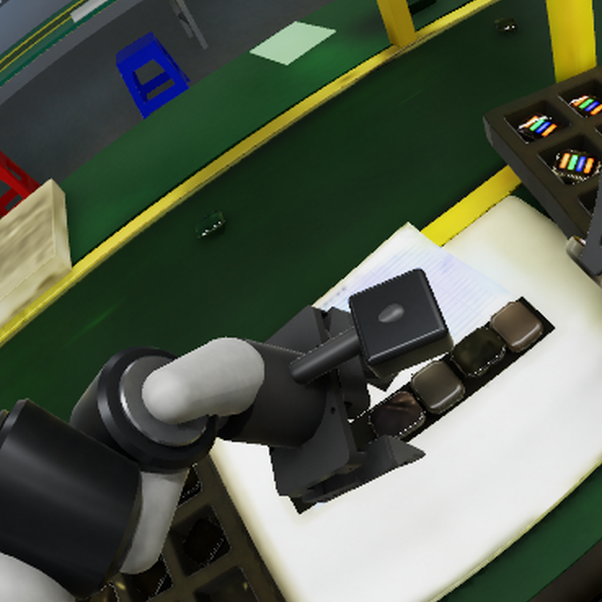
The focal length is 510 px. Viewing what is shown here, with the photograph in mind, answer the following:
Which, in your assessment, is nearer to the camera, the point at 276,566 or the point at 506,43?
the point at 276,566

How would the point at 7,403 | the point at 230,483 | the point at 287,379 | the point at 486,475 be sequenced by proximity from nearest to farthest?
1. the point at 287,379
2. the point at 486,475
3. the point at 230,483
4. the point at 7,403

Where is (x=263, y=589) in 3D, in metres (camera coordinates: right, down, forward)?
(-0.041, 0.270, 0.425)

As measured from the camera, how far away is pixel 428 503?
42.4 cm

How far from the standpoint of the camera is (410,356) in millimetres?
233

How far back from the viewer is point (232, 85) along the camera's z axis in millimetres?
1084

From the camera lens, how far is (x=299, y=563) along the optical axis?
0.439 m

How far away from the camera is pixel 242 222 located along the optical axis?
2.597 ft

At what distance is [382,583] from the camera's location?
0.400 meters

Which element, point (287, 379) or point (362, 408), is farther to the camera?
point (362, 408)

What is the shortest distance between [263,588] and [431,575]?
6.05 inches

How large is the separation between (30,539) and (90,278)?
805 millimetres

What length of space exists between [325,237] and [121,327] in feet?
1.152

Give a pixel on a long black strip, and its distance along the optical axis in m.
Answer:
[488, 376], 0.462 m

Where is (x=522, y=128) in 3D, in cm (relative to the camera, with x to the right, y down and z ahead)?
(25.3, -19.6, 51.8)

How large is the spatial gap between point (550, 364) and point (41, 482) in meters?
0.436

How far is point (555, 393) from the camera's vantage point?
1.397 feet

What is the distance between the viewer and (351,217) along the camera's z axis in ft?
2.302
